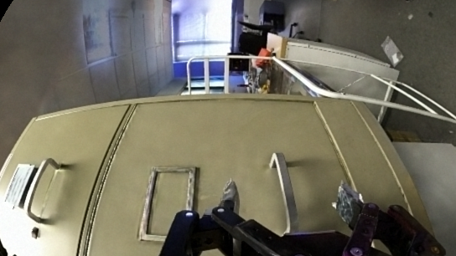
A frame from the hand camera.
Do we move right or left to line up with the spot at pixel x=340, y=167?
right

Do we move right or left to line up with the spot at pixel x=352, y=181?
right

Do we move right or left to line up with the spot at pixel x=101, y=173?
left

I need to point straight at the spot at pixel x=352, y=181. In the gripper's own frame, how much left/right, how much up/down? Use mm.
right: 94 mm and down: 13 mm

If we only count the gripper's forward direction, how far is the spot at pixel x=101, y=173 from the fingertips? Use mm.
24 mm

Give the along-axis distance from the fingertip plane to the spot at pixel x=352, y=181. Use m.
0.05 m

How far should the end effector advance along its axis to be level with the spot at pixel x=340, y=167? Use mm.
68 mm

